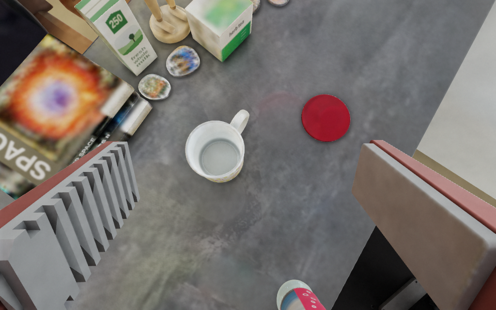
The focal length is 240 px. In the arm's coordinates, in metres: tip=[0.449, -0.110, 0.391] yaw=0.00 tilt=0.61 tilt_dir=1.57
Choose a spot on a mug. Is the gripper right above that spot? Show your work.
Mug: at (223, 143)
Spot straight below the gripper: (240, 190)
Offset right in the image ≈ -0.029 m
Offset up in the image ≈ 0.080 m
Image right, in the arm's axes = (cos(yaw), sin(yaw)) = (cos(0.00), sin(0.00)) = (1.000, 0.000)
Image up, in the arm's axes = (-sin(yaw), cos(yaw)) = (0.000, 1.000)
Move = offset right · image right + offset up · image up = -0.029 · (1.000, 0.000) + 0.080 · (0.000, 1.000) = (-0.029, 0.080) m
Goal = tip + move = (0.449, -0.110) + (-0.029, 0.080) = (0.420, -0.030) m
Length of the move = √((-0.029)² + 0.080²) = 0.085 m
Lined up (within 0.02 m)? 0.085 ≥ 0.02, so no
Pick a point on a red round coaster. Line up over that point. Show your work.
Red round coaster: at (327, 124)
Spot straight below the gripper: (240, 190)
Offset right in the image ≈ 0.155 m
Offset up in the image ≈ 0.116 m
Image right, in the arm's axes = (cos(yaw), sin(yaw)) = (cos(0.00), sin(0.00)) = (1.000, 0.000)
Image up, in the arm's axes = (-sin(yaw), cos(yaw)) = (0.000, 1.000)
Move = offset right · image right + offset up · image up = 0.155 · (1.000, 0.000) + 0.116 · (0.000, 1.000) = (0.155, 0.116) m
Goal = tip + move = (0.449, -0.110) + (0.155, 0.116) = (0.604, 0.006) m
Length of the move = √(0.155² + 0.116²) = 0.194 m
Lined up already (within 0.02 m)? 0.194 ≥ 0.02, so no
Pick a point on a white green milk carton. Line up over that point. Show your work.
White green milk carton: at (112, 15)
Spot straight below the gripper: (240, 190)
Offset right in the image ≈ -0.169 m
Offset up in the image ≈ 0.228 m
Image right, in the arm's axes = (cos(yaw), sin(yaw)) = (cos(0.00), sin(0.00)) = (1.000, 0.000)
Image up, in the arm's axes = (-sin(yaw), cos(yaw)) = (0.000, 1.000)
Move = offset right · image right + offset up · image up = -0.169 · (1.000, 0.000) + 0.228 · (0.000, 1.000) = (-0.169, 0.228) m
Goal = tip + move = (0.449, -0.110) + (-0.169, 0.228) = (0.280, 0.118) m
Length of the move = √((-0.169)² + 0.228²) = 0.284 m
Lined up already (within 0.02 m)? 0.284 ≥ 0.02, so no
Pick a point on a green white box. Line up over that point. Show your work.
Green white box: at (213, 32)
Spot straight below the gripper: (240, 190)
Offset right in the image ≈ -0.042 m
Offset up in the image ≈ 0.242 m
Image right, in the arm's axes = (cos(yaw), sin(yaw)) = (cos(0.00), sin(0.00)) = (1.000, 0.000)
Image up, in the arm's axes = (-sin(yaw), cos(yaw)) = (0.000, 1.000)
Move = offset right · image right + offset up · image up = -0.042 · (1.000, 0.000) + 0.242 · (0.000, 1.000) = (-0.042, 0.242) m
Goal = tip + move = (0.449, -0.110) + (-0.042, 0.242) = (0.407, 0.132) m
Length of the move = √((-0.042)² + 0.242²) = 0.246 m
Lined up already (within 0.02 m)? 0.246 ≥ 0.02, so no
